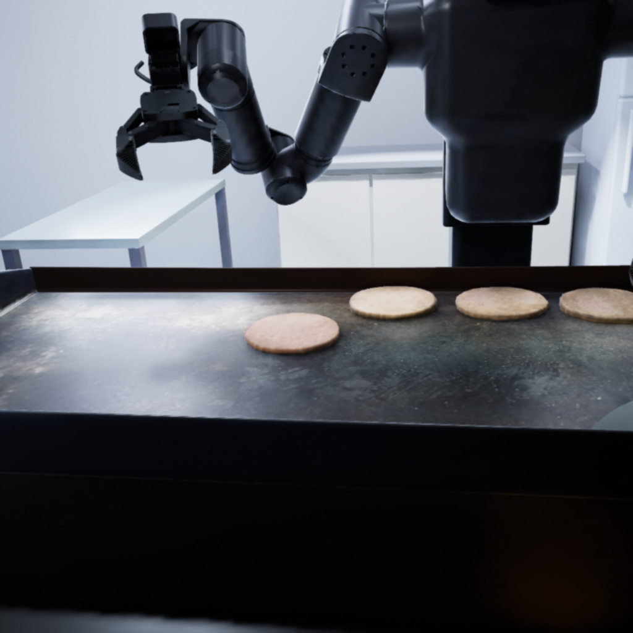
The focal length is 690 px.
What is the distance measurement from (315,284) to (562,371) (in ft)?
1.32

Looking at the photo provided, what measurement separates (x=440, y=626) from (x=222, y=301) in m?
0.55

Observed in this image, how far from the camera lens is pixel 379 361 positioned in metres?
0.79

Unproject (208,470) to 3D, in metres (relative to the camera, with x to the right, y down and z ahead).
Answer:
(-0.092, 0.130, 0.579)

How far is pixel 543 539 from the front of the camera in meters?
0.57

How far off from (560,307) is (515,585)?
424 mm

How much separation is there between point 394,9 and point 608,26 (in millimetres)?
303

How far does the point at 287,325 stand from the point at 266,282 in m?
0.17

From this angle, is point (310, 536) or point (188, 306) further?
point (188, 306)

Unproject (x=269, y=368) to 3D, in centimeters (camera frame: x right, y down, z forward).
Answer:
(-5.4, 5.9, 78.9)

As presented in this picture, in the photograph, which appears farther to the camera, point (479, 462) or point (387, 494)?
point (387, 494)

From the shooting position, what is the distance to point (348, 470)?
1.834 ft

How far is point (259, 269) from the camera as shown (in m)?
1.03

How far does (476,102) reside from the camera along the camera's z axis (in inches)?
40.14

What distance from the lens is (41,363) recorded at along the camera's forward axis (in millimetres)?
834

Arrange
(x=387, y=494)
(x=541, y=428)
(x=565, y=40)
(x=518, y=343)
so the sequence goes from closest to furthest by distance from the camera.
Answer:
(x=541, y=428), (x=387, y=494), (x=518, y=343), (x=565, y=40)

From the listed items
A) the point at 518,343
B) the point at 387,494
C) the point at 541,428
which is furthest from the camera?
the point at 518,343

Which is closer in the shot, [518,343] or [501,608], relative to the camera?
[501,608]

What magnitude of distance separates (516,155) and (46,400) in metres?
0.76

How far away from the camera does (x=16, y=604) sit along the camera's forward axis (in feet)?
2.24

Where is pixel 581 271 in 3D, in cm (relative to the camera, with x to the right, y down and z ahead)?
(37.0, -6.3, 96.0)

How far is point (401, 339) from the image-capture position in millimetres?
845

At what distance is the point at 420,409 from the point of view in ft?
2.24
